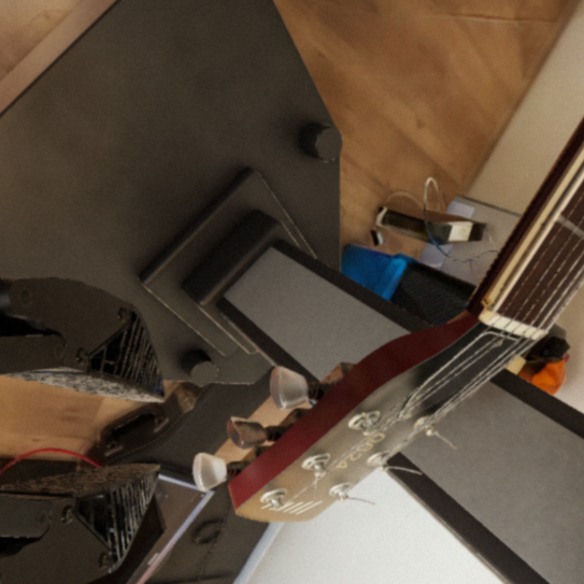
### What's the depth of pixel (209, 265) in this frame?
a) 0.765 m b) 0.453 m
a) 0.765 m

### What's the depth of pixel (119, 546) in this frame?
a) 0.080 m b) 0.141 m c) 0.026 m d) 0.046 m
b) 0.141 m

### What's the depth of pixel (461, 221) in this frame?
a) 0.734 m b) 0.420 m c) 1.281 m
c) 1.281 m

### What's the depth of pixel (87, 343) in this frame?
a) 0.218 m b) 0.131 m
b) 0.131 m

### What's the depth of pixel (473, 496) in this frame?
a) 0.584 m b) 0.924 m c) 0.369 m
c) 0.369 m

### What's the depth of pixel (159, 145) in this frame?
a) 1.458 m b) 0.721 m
b) 0.721 m

